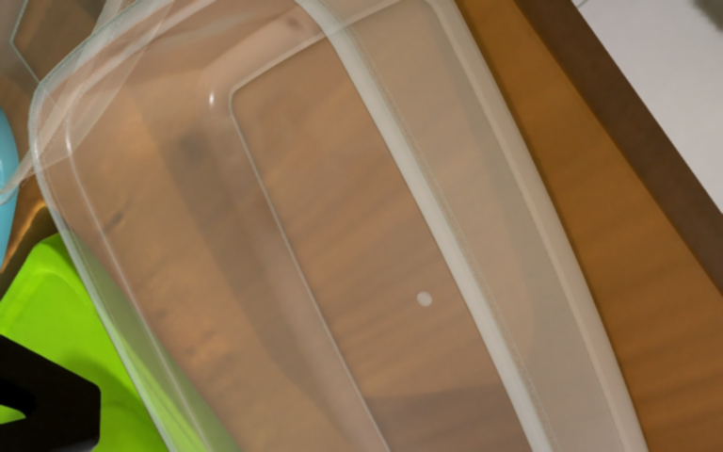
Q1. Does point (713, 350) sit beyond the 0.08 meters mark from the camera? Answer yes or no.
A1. Yes

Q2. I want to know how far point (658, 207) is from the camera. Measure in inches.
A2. The depth is 6.5 inches.

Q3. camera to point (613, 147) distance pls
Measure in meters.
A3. Roughly 0.165 meters from the viewpoint.

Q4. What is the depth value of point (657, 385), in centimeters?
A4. Roughly 18.1 centimeters.

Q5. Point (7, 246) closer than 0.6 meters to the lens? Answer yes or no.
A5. Yes

